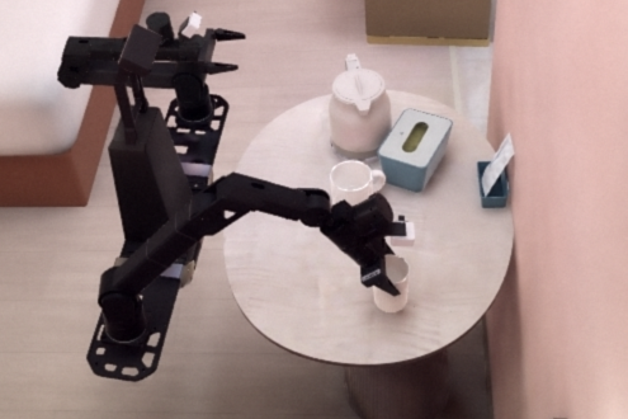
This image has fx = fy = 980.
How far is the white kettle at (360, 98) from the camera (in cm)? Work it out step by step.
Real size ≈ 21.5 cm
Edge pixels: (360, 63), (360, 158)
Apparent size = 158 − 63 = 95 px
Distance from the camera = focal length × real size ÷ apparent size = 980 × 21.5 ÷ 95 = 221.8 cm
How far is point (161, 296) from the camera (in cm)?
212.7
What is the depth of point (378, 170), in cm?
212.6
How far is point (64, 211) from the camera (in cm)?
333.0
